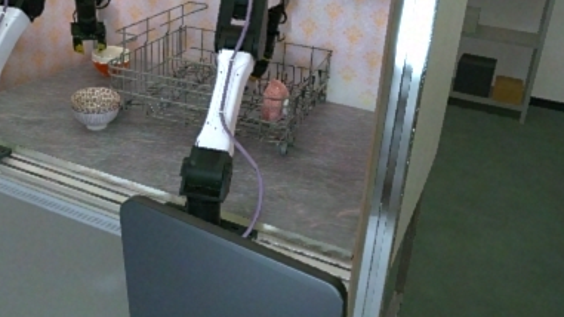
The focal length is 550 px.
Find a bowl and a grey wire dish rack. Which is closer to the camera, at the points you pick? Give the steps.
Bowl: at (86, 95), depth ≈ 140.8 cm
Grey wire dish rack: at (212, 73), depth ≈ 172.6 cm
Depths: 140.8 < 172.6
Closer: bowl
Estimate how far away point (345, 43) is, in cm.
164.6
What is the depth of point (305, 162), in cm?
131.5
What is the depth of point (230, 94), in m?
1.02
